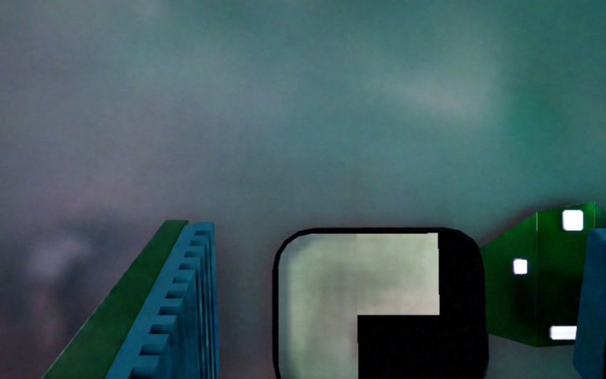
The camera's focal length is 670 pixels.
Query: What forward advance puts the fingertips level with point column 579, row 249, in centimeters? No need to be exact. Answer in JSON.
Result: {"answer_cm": 3}
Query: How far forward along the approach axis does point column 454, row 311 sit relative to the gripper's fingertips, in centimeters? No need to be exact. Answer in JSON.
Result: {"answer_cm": 3}
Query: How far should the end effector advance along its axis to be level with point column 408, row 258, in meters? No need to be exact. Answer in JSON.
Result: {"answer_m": 0.04}
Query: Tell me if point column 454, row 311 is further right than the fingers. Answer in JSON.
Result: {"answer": true}
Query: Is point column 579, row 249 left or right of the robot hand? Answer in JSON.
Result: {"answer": "right"}
